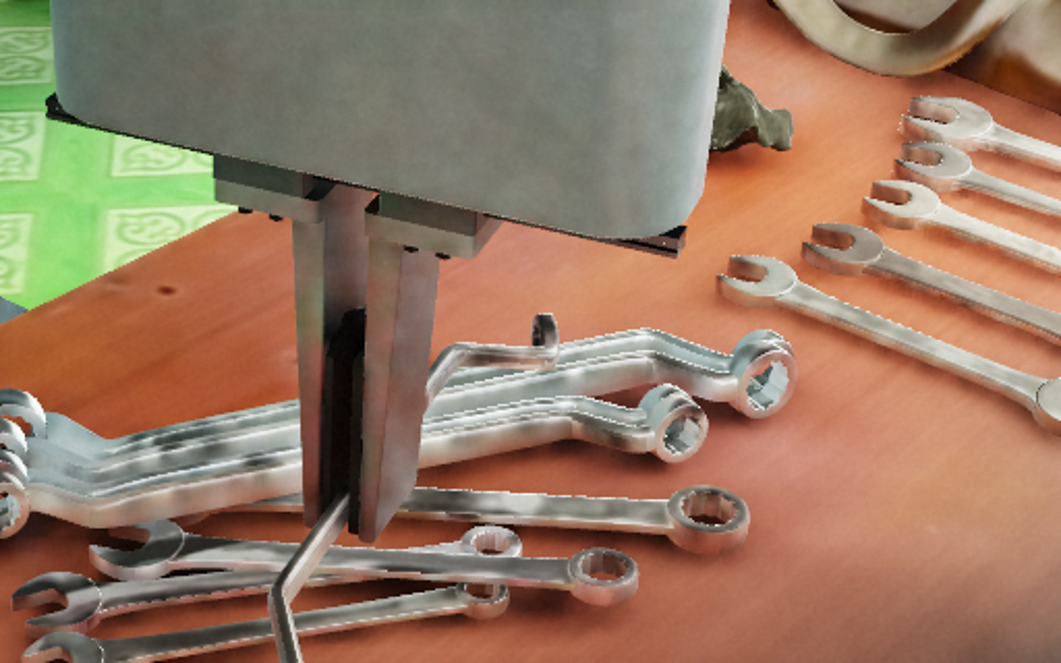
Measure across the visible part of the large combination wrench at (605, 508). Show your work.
True size ~ 8.8 cm
Edge pixels: (447, 489), (747, 525)
Apparent size = sqrt((747 - 447)**2 + (525 - 489)**2) = 302 px
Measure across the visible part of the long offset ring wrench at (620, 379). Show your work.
True size ~ 10.0 cm
Edge pixels: (487, 380), (797, 378)
Apparent size = sqrt((797 - 487)**2 + (380 - 378)**2) = 310 px
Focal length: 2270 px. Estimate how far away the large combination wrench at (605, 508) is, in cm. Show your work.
Depth = focal length * true size / apparent size = 2270 * 8.8 / 302 = 66.1 cm
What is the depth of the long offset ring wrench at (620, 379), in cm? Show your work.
Depth = focal length * true size / apparent size = 2270 * 10.0 / 310 = 73.2 cm
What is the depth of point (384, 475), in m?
0.56
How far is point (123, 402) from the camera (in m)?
0.70
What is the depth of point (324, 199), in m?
0.52
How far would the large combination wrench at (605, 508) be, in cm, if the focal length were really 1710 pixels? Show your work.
Depth = focal length * true size / apparent size = 1710 * 8.8 / 302 = 49.8 cm
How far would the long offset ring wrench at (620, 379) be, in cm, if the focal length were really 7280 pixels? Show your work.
Depth = focal length * true size / apparent size = 7280 * 10.0 / 310 = 234.8 cm
